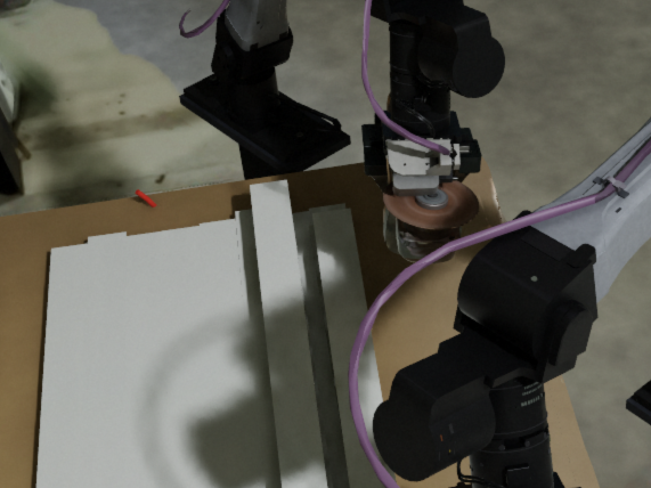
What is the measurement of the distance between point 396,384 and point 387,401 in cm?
1.7

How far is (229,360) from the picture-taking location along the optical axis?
145.2 cm

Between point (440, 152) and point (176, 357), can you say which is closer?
point (440, 152)

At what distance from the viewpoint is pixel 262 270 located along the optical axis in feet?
4.91

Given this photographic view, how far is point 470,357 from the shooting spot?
3.012 feet

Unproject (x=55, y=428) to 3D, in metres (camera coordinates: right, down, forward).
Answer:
(-0.263, 0.180, 1.403)

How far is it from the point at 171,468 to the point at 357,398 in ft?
1.67

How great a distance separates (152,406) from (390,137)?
35.6 cm

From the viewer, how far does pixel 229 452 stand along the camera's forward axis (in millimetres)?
1356

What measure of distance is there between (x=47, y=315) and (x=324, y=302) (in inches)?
11.98

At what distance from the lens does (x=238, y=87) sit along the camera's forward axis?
1.75 metres

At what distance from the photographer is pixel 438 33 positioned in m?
1.27

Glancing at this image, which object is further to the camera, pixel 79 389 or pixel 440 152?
pixel 79 389

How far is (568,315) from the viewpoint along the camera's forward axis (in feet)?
2.93

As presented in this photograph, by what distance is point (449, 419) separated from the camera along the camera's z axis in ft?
2.93

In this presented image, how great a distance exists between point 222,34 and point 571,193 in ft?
2.72

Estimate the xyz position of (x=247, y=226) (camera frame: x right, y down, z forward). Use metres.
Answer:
(-0.087, -0.019, 1.614)

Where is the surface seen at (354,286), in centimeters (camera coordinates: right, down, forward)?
(2.9, 4.4, 146.4)

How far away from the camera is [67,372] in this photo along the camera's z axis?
1.46 m

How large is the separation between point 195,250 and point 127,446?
28.9 centimetres
